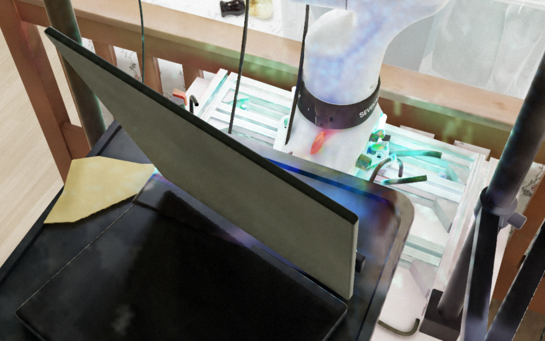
Operator: What's the range from the camera to the laptop at [274, 264]? Give it in inches.
Robot: 28.4 inches
Operator: What's the range from the camera to the yellow-tan sheet at [97, 174]? Give it in inches.
Robot: 32.1 inches
Operator: What's the range from the camera to the spot at pixel [275, 84]? Give it in inches.
Robot: 49.4 inches
Operator: What's the range from the camera to the spot at pixel [259, 220]? Give it in inches.
Robot: 25.7 inches
